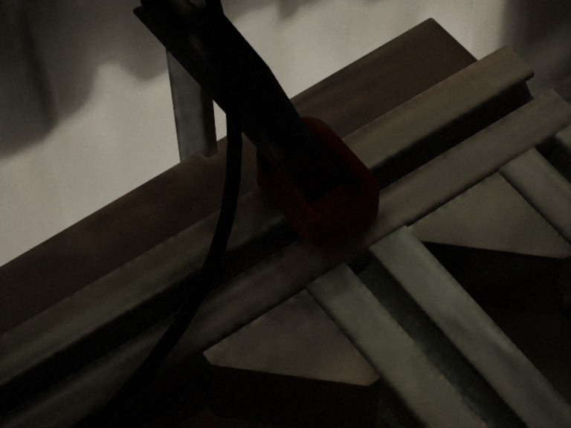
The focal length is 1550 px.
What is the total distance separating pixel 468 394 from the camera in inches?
17.83

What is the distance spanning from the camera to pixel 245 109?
18.51 inches

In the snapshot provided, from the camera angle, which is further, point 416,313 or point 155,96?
point 155,96

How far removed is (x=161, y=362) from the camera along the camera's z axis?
43.7 cm

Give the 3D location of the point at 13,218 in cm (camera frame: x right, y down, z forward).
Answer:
(-18.7, 0.3, 106.7)

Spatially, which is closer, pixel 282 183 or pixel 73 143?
pixel 282 183

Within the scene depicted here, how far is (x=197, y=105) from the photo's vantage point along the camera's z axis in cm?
51.4

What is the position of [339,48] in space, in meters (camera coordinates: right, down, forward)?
(0.038, -0.116, 1.091)

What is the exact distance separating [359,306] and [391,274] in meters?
0.015

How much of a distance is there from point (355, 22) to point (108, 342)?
25.23 inches

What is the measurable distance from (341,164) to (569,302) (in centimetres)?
8.6

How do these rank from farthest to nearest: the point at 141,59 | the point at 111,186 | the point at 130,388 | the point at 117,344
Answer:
1. the point at 111,186
2. the point at 141,59
3. the point at 117,344
4. the point at 130,388

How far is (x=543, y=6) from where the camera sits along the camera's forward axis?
1169 mm

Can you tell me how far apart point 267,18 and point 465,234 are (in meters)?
0.582

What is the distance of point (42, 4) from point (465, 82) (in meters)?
0.483

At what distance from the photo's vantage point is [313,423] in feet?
1.534

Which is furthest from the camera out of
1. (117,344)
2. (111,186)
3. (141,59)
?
(111,186)

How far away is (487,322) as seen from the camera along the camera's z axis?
0.453 meters

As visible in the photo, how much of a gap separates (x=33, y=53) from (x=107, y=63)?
0.054 meters

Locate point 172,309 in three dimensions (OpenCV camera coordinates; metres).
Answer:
(-0.034, 0.029, 0.470)

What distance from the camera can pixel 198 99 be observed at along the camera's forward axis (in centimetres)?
50.9

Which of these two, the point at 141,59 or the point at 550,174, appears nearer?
the point at 550,174

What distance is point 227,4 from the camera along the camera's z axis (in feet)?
3.299
